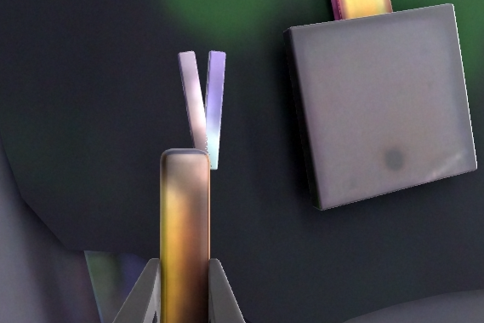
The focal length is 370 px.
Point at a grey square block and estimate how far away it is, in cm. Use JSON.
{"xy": [355, 83], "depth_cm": 19.7}
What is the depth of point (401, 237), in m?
0.222
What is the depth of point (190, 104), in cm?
13.0
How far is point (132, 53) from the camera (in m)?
0.192
